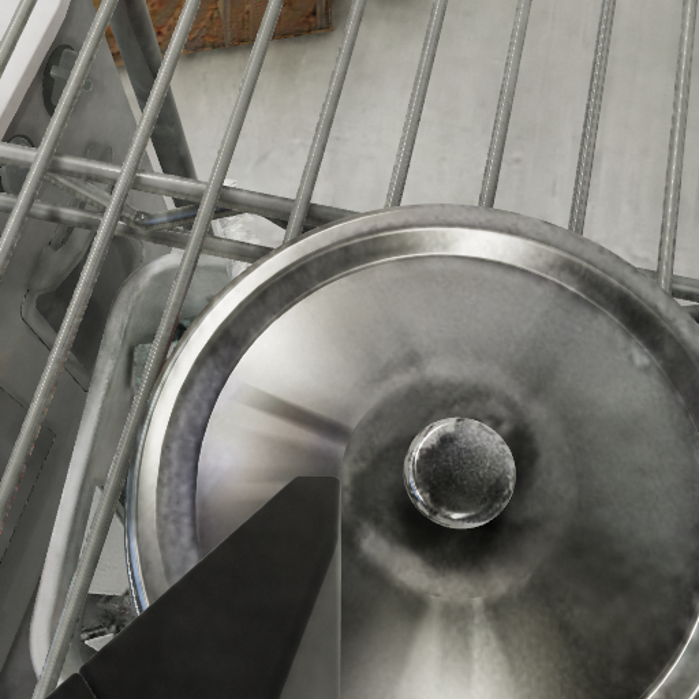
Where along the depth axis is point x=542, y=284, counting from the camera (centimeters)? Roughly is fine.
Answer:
14 cm.
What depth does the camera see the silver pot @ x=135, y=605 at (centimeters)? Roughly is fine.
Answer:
12 cm.
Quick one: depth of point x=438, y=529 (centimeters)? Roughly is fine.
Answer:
13 cm.
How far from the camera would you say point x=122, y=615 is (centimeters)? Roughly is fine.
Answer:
62 cm.
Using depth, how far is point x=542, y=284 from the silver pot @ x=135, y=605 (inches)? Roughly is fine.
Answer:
3 in.
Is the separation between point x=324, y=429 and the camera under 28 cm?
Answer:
Yes.
